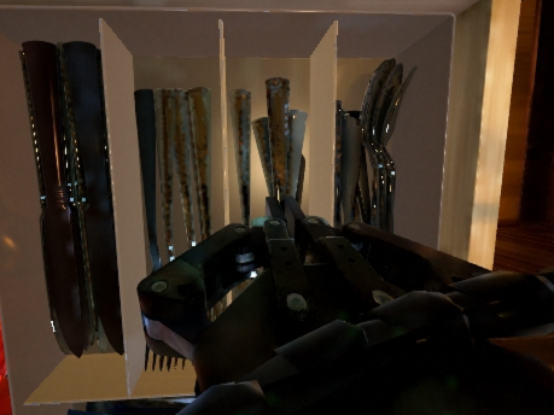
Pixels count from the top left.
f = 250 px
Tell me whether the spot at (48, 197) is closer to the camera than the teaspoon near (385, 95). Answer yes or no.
Yes
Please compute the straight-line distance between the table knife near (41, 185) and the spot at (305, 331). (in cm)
It's about 20.3 cm.
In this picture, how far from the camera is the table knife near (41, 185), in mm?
Its depth is about 156 mm.
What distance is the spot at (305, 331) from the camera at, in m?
Roughly 0.070 m.
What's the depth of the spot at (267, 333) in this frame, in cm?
I'd say 7.0 cm.
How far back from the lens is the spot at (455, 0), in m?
Its depth is about 0.159 m.
